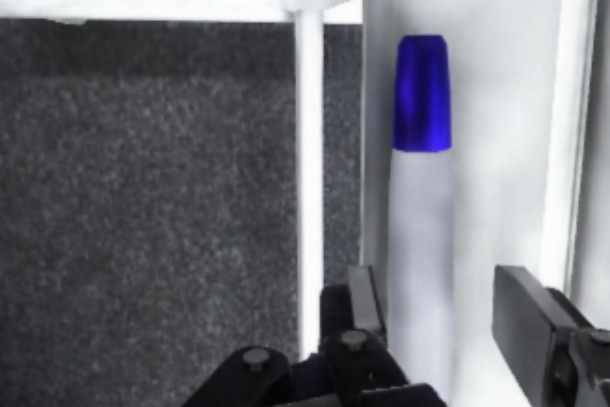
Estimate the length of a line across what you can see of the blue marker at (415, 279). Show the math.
True span ≈ 1.7 cm
Edges: (388, 279), (453, 279)
Span in pixels = 453 - 388 = 65 px
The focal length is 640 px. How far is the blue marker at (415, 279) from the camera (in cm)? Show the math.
Depth = focal length * true span / span in pixels = 640 * 1.7 / 65 = 16.7 cm
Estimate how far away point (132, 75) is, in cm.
88.4
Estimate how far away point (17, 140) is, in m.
0.873
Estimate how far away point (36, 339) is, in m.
0.938
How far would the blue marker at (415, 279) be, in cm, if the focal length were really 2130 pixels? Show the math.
Depth = focal length * true span / span in pixels = 2130 * 1.7 / 65 = 55.7 cm
